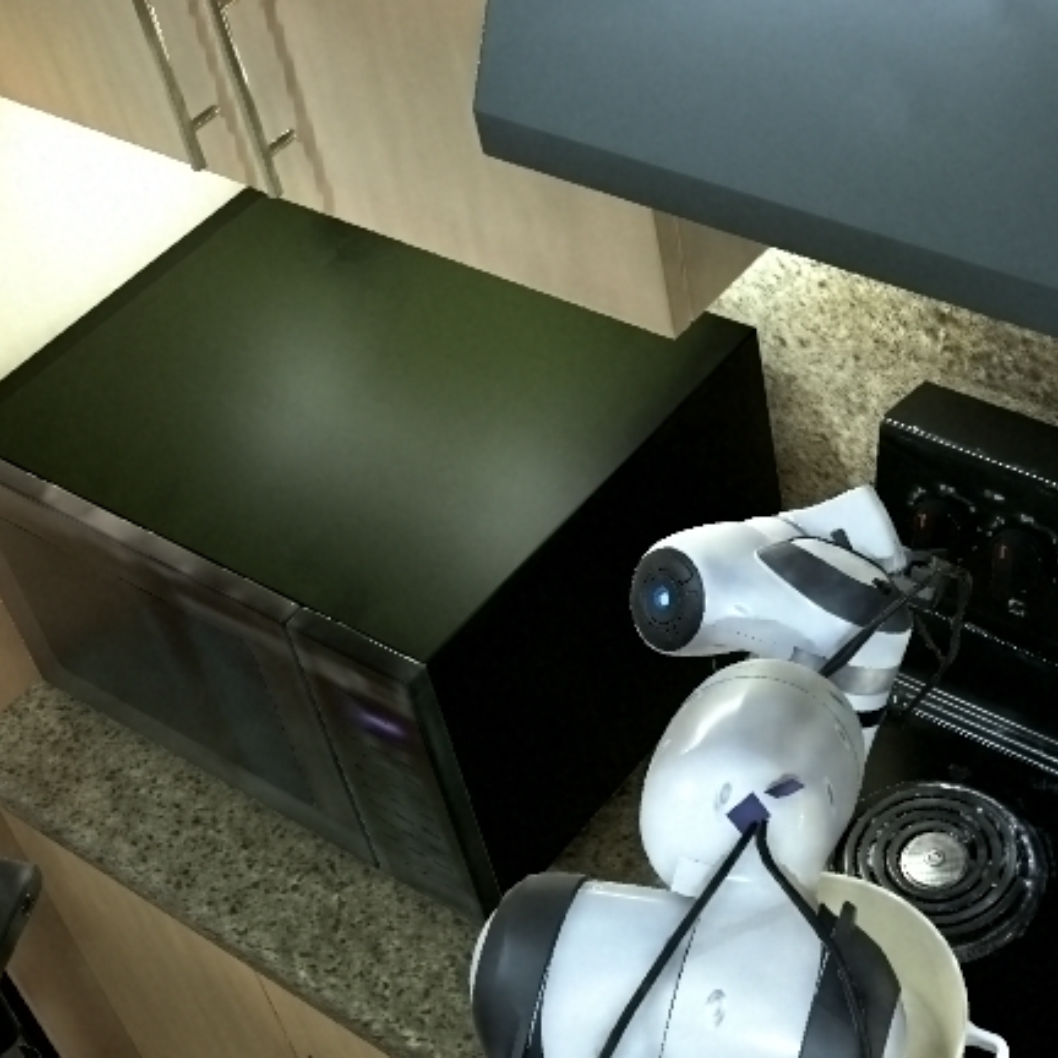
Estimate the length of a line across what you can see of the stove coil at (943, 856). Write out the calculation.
Actual size ≈ 14.7 cm
Opposite edges: (869, 808), (1013, 901)
Size in pixels = √((1013 − 869)² + (901 − 808)²) = 171 px
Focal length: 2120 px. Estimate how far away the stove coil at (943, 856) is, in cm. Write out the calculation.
Depth = focal length × actual size ÷ size in pixels = 2120 × 14.7 ÷ 171 = 182.2 cm
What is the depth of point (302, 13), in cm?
146.5
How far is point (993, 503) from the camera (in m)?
1.663
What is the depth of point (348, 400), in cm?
183.3
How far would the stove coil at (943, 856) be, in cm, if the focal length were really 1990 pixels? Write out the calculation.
Depth = focal length × actual size ÷ size in pixels = 1990 × 14.7 ÷ 171 = 171.1 cm
